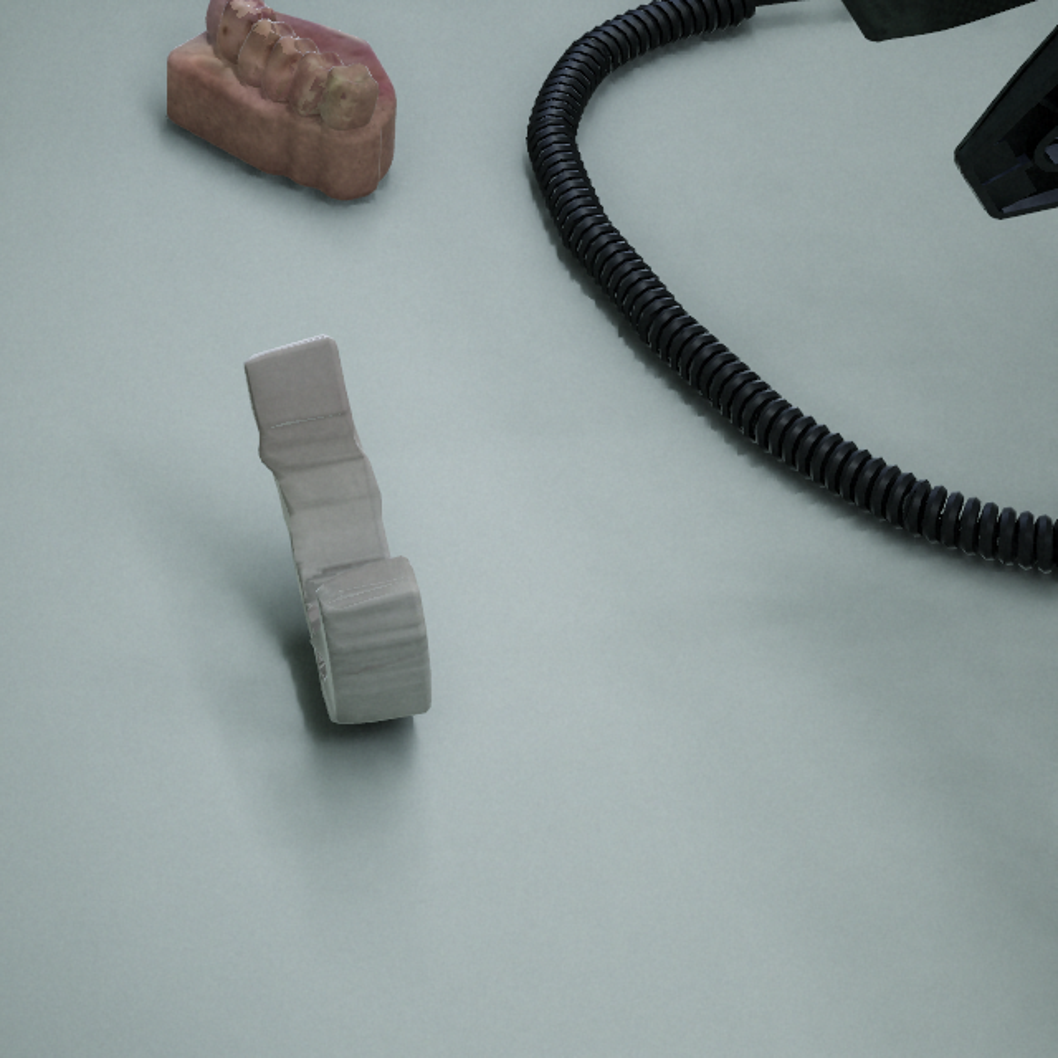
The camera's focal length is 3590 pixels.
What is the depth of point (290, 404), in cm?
60.3
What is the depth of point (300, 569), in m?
0.61
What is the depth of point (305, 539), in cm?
60.9
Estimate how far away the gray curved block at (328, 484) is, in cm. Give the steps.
True size ≈ 6.7 cm
Edges: (291, 344), (391, 718)
Size in the image = √((391 - 291)² + (718 - 344)²) = 387 px
Distance = focal length × true size / size in the image = 3590 × 6.7 / 387 = 62.2 cm
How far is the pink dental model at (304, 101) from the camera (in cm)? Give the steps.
True size ≈ 5.1 cm
Edges: (171, 50), (394, 136)
Size in the image = √((394 - 171)² + (136 - 50)²) = 239 px
Distance = focal length × true size / size in the image = 3590 × 5.1 / 239 = 76.6 cm
